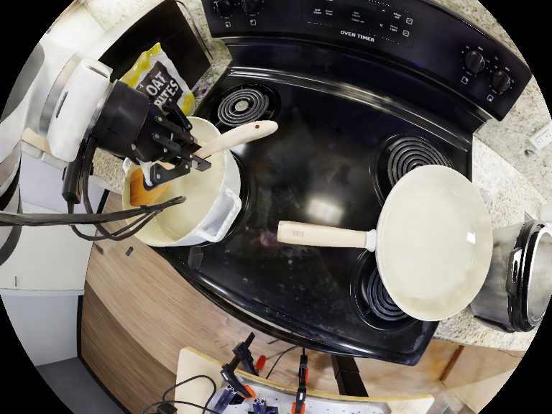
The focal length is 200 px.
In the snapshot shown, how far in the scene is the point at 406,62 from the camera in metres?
0.260

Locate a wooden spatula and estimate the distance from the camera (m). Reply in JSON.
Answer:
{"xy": [240, 132], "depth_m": 0.225}

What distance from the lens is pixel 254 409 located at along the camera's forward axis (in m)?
0.275

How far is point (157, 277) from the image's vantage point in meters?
1.368

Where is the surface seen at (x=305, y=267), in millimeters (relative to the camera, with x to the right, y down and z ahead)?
(54, 110, 353)

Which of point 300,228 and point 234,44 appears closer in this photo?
point 300,228

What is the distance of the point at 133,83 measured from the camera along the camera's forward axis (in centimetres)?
33.1

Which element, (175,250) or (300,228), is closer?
(300,228)

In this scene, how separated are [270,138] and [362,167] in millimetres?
208

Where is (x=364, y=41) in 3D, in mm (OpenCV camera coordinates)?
(174, -324, 267)

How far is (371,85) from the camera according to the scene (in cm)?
40.2

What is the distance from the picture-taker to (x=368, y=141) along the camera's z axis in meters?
0.387

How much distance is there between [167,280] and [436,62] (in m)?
1.843

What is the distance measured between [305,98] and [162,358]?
6.816 feet

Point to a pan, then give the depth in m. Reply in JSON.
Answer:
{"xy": [440, 255], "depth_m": 0.285}

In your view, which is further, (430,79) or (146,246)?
(146,246)

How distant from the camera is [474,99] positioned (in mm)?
220

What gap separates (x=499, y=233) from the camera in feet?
0.791

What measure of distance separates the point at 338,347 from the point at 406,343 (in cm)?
14.9
